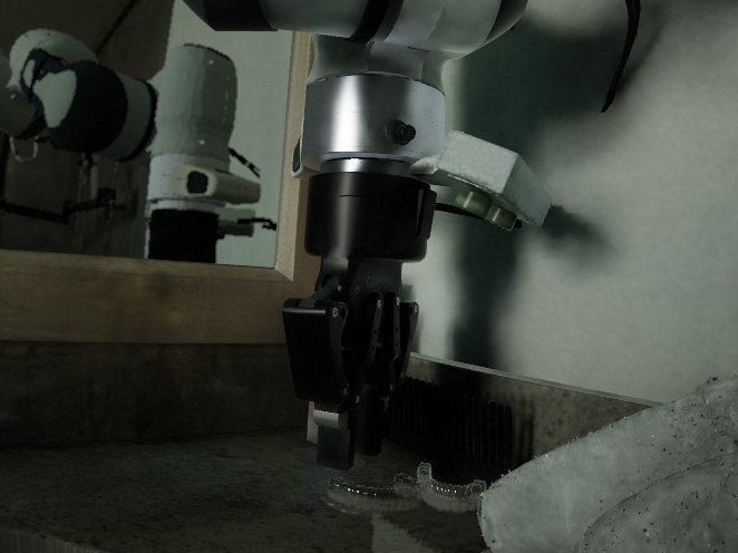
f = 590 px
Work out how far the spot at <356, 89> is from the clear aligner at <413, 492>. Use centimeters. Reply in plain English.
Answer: 24.7 centimetres
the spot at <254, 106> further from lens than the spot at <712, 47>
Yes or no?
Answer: Yes.
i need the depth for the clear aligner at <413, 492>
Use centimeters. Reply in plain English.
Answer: The depth is 36.0 centimetres.
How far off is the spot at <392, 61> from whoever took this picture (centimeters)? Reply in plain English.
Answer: 31.8 centimetres from the camera.
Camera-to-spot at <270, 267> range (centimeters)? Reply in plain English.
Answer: The spot at <270, 267> sits about 50.0 centimetres away.
